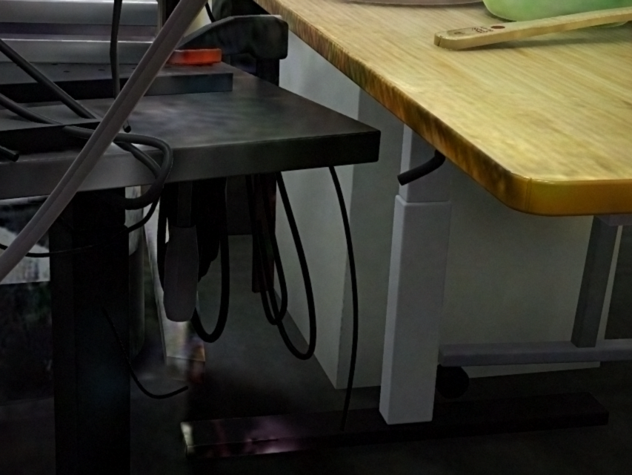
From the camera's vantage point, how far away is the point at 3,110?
26.15 inches

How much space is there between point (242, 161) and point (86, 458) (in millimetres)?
428

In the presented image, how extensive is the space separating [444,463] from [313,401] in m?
0.289

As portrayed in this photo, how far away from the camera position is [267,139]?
70.2 cm

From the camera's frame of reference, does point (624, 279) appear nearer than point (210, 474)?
No

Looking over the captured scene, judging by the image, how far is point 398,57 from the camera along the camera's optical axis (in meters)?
0.811

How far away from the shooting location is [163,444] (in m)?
1.887

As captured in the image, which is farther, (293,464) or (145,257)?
(145,257)

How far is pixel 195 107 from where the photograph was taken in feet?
2.519

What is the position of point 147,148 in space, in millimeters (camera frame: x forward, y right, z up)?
(666, -98, 52)

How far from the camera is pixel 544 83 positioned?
75.2 cm

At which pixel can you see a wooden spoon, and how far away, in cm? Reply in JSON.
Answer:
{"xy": [459, 39], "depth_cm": 84.3}

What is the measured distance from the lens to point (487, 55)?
835mm

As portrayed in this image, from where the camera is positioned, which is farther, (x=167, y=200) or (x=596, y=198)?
(x=167, y=200)

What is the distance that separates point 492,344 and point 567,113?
4.702 feet

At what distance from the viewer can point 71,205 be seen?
0.941m

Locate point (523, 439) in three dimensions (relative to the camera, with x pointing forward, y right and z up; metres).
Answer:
(1.965, 0.354, -0.345)

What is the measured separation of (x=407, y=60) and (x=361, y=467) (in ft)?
3.811
